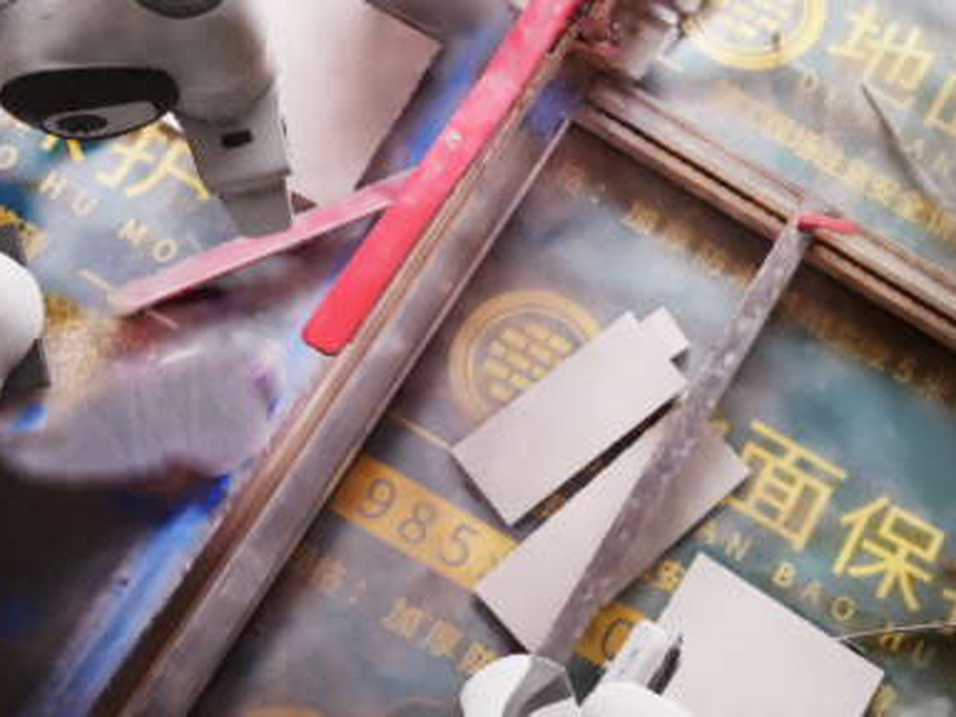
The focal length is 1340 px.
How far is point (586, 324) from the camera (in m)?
1.420
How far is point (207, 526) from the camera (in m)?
1.337
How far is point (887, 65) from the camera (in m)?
1.505
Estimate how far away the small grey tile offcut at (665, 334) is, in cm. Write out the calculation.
Physical size ≈ 5.2 cm
Opposite edges: (650, 313), (679, 353)
Size in pixels = √((679 − 650)² + (353 − 313)²) = 49 px
Depth = focal length × physical size ÷ size in pixels = 1340 × 5.2 ÷ 49 = 142.2 cm
